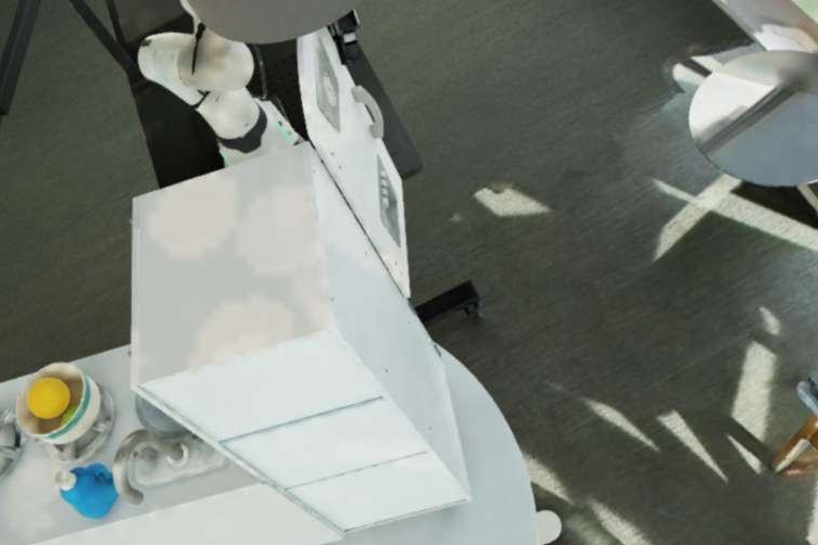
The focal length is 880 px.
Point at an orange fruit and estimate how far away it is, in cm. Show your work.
Position in the image: (40, 403)
Opposite edges: (27, 397), (69, 397)
Span in the image = 69 - 27 = 42 px
Real span ≈ 6.5 cm
Distance = focal length · real span / span in the image = 880 · 6.5 / 42 = 136.2 cm
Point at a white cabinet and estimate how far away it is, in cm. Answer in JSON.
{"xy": [253, 352], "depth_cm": 101.0}
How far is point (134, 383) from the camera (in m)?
1.031
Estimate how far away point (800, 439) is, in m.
2.115
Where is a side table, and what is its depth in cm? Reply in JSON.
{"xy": [802, 102], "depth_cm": 233.2}
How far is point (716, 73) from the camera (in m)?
2.458
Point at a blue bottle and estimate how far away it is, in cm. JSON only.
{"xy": [90, 492], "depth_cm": 131.7}
